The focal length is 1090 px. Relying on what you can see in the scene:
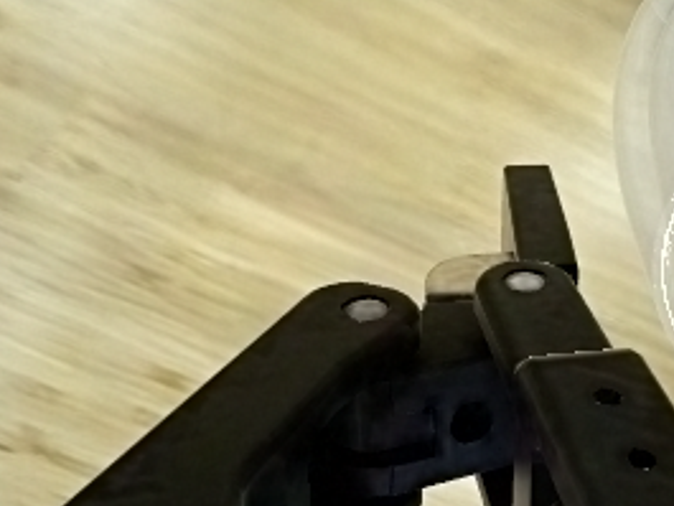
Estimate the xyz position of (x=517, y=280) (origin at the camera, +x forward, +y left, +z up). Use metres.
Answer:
(0.125, -0.021, -0.003)

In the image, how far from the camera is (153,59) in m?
0.325

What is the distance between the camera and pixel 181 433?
0.103 meters

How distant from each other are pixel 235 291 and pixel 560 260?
24.8 centimetres

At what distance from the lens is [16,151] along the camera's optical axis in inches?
13.92

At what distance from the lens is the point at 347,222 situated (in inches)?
13.78

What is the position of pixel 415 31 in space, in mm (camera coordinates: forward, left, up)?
(305, -22, 63)

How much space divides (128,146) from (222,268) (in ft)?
0.173

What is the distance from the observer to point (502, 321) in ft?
0.384

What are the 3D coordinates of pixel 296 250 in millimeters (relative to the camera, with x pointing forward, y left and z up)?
(360, 13, 1)

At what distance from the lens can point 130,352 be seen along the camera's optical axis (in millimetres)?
400

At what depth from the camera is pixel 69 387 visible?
415 millimetres

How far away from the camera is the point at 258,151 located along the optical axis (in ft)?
1.112

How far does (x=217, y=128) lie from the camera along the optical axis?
33.6 cm
